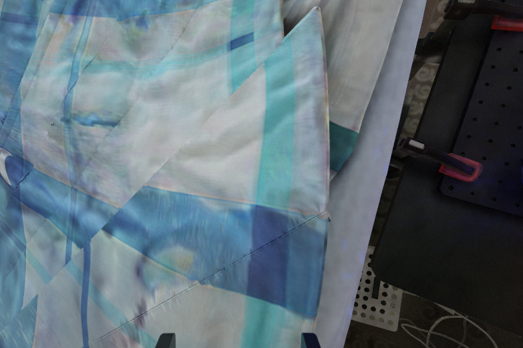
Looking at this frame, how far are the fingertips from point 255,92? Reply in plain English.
roughly 154 mm

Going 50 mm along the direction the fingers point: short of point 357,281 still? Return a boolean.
true

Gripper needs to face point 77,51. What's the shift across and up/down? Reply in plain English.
173 mm left and 188 mm up, roughly.

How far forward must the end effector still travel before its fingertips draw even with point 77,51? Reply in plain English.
It's 179 mm.

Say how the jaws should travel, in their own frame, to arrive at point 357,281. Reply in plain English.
You'd move 108 mm right, 34 mm down and 108 mm forward.

